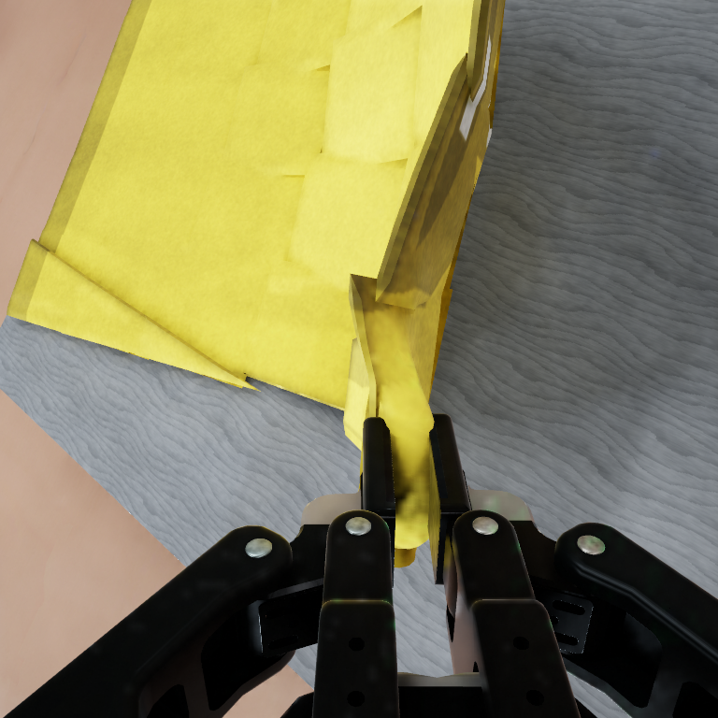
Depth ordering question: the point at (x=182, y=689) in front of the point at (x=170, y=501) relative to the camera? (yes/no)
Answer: Yes
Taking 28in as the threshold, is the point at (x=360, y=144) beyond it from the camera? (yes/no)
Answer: No
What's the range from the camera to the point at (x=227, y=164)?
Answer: 16.6in
